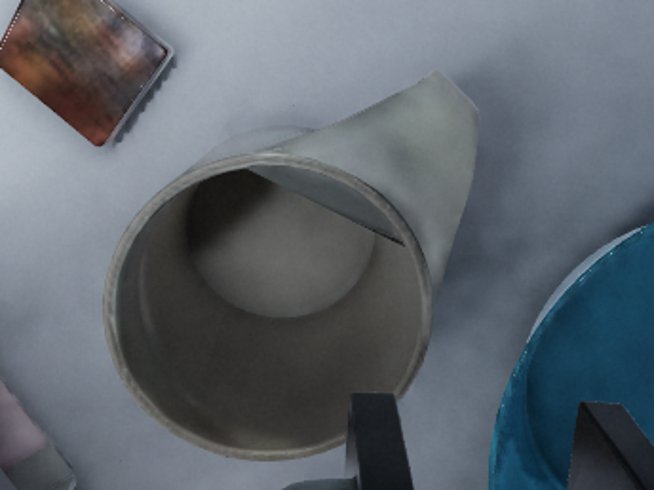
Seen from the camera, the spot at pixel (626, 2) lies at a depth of 343 millimeters.
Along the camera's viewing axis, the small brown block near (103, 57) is 326 millimeters out.
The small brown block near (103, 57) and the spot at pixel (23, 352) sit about 111 millimeters from each other.
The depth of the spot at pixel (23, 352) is 363 millimeters.
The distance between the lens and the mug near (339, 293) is 359 millimeters.
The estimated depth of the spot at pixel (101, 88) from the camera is 328 millimeters.
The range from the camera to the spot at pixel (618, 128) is 353 millimeters.
